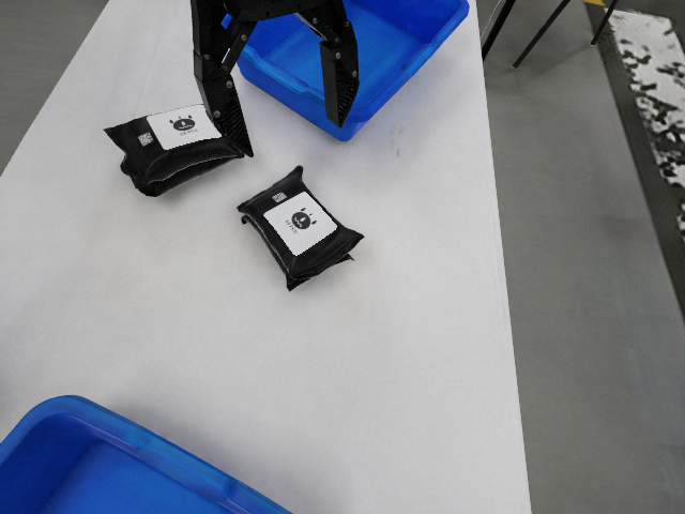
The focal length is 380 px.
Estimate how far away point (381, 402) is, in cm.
38.8
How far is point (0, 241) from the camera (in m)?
0.404
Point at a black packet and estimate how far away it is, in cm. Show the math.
Position in the image: (168, 138)
Edge pixels: (163, 112), (182, 169)
Size in the image = √((182 - 163)² + (169 - 112)²) = 60 px
True size ≈ 6.7 cm
Distance = focal length · true size / size in the image = 380 · 6.7 / 60 = 42.4 cm
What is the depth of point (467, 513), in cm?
35.6
